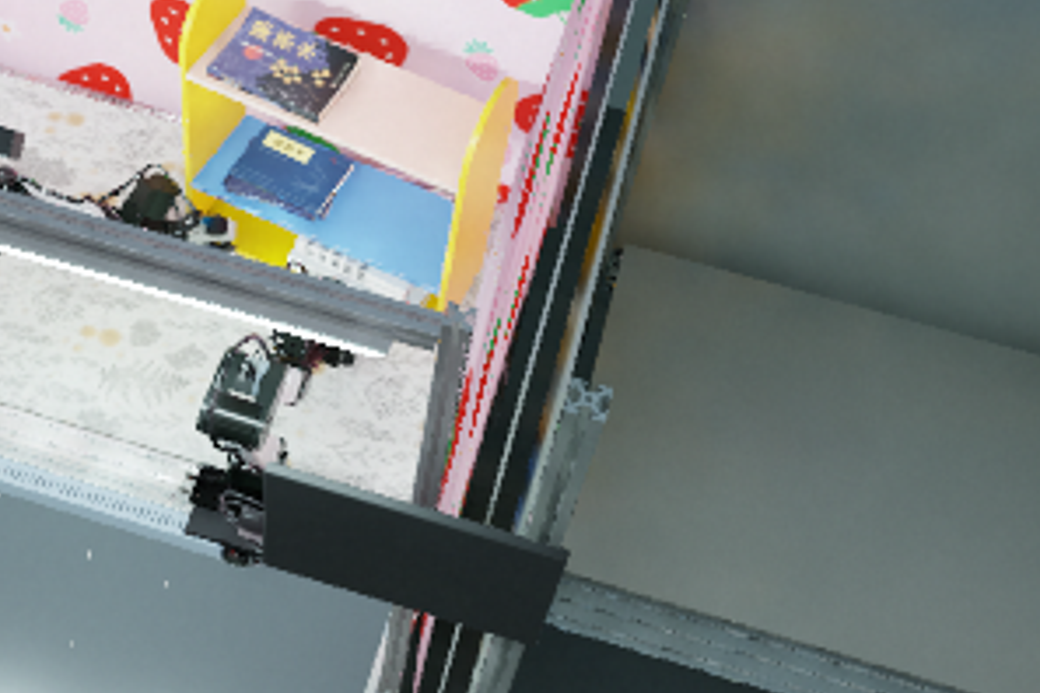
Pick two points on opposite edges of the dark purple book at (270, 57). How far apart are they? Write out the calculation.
Actual size ≈ 20.7 cm
Edge pixels: (231, 39), (342, 91)
Size in the image = √((342 - 231)² + (91 - 39)²) = 123 px
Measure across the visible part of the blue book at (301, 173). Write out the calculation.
Actual size ≈ 18.4 cm
Edge pixels: (245, 147), (335, 189)
Size in the image = √((335 - 245)² + (189 - 147)²) = 99 px
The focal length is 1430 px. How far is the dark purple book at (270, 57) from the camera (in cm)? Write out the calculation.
Distance = focal length · actual size / size in the image = 1430 · 20.7 / 123 = 240.7 cm
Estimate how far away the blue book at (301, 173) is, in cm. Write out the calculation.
Distance = focal length · actual size / size in the image = 1430 · 18.4 / 99 = 265.8 cm
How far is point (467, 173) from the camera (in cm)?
217.5
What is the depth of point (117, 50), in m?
2.77
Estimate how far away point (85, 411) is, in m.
2.37
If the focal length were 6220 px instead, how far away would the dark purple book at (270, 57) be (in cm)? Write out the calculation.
Distance = focal length · actual size / size in the image = 6220 · 20.7 / 123 = 1046.8 cm
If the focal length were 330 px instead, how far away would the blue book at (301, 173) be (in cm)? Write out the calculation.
Distance = focal length · actual size / size in the image = 330 · 18.4 / 99 = 61.3 cm
